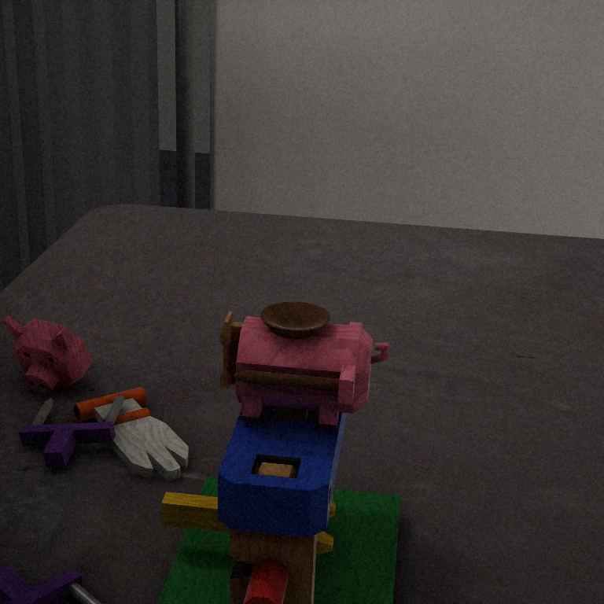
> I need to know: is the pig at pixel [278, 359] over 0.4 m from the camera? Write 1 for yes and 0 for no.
1
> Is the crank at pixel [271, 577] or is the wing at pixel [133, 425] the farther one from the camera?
The wing
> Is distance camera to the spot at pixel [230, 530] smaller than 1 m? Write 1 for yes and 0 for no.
1
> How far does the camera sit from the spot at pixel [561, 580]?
0.650 m
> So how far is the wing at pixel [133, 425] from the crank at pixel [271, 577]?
0.271 m
